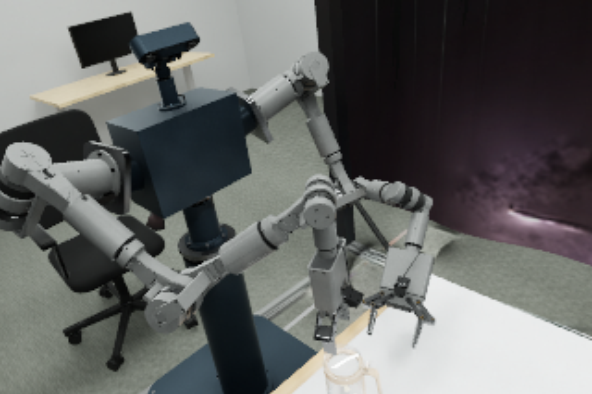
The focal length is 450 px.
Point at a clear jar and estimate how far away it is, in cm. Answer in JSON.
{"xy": [337, 369], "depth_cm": 86.2}
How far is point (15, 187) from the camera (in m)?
0.792
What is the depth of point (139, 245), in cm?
77.5
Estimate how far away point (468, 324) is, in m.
1.046
